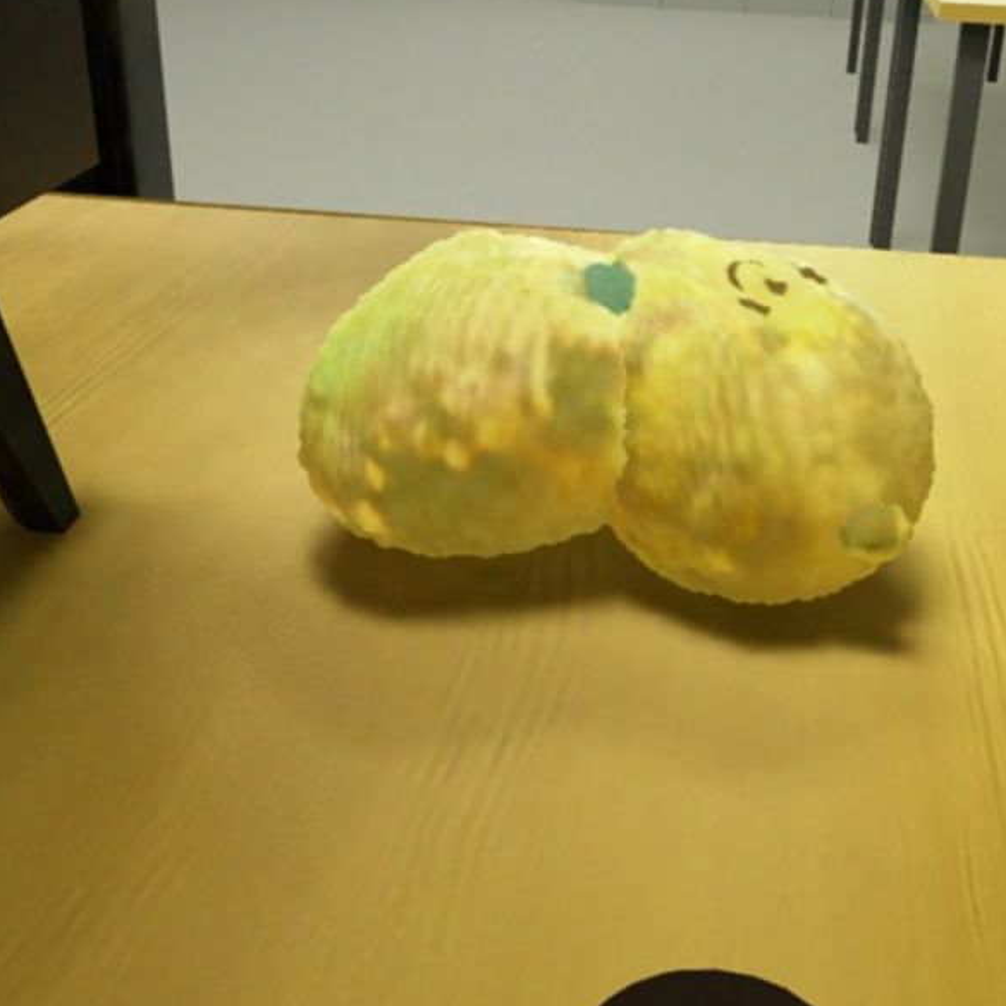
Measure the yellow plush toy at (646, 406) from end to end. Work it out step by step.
Actual span ~ 19.4 cm
Opposite edges: (316, 358), (933, 449)
Span in the image = sqrt((933 - 316)**2 + (449 - 358)**2) = 624 px
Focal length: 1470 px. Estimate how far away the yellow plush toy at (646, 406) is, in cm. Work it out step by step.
Depth = focal length * actual span / span in the image = 1470 * 19.4 / 624 = 45.7 cm
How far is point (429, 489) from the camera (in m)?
0.442
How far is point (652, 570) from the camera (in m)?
0.483
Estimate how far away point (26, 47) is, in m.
0.424
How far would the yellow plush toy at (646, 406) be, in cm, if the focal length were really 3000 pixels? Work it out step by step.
Depth = focal length * actual span / span in the image = 3000 * 19.4 / 624 = 93.3 cm
